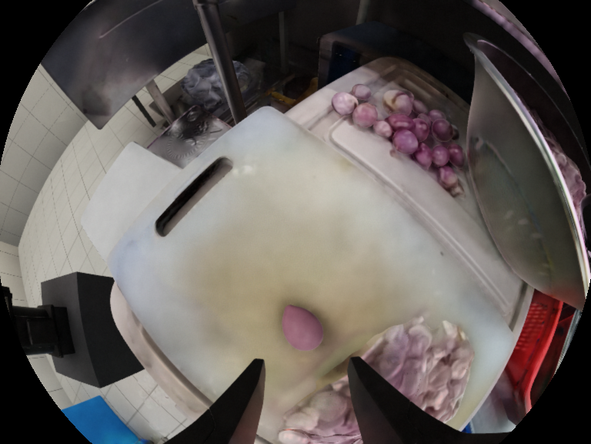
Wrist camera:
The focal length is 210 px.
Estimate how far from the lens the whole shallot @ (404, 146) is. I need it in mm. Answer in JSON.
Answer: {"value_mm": 162}
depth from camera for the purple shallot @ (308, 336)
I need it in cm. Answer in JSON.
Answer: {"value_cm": 10.2}
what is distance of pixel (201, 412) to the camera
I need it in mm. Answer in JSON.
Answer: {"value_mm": 108}
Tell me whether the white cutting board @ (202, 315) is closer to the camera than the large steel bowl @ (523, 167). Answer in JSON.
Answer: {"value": false}
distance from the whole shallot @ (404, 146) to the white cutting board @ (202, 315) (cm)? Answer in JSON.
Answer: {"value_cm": 21.5}
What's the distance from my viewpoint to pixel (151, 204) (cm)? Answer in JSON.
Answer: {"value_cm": 14.7}
